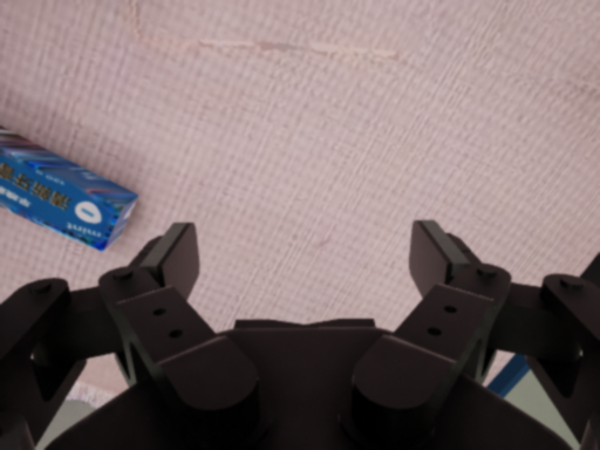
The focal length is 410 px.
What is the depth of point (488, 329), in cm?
9.0
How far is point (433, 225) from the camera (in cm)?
14.1
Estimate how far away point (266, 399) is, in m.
0.068
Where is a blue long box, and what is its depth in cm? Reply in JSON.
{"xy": [34, 184], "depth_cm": 35.0}
